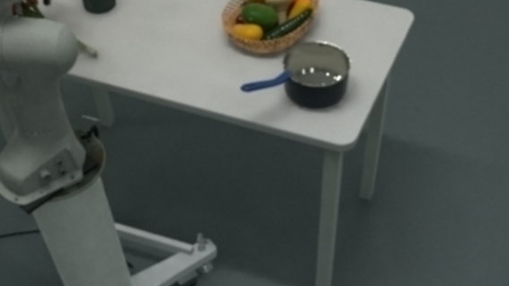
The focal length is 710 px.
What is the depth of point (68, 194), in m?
1.634
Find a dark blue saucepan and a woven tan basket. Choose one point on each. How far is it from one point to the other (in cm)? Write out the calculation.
Dark blue saucepan: pixel (325, 70), depth ≈ 185.8 cm
Woven tan basket: pixel (298, 35), depth ≈ 191.1 cm
Offset across the image ≈ 12.7 cm
Depth offset = 191.1 - 185.8 = 5.3 cm
Distance = √(offset across the image² + depth offset²) = √(12.7² + 5.3²) = 13.8 cm
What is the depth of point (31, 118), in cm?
151.2
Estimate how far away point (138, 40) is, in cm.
195.8
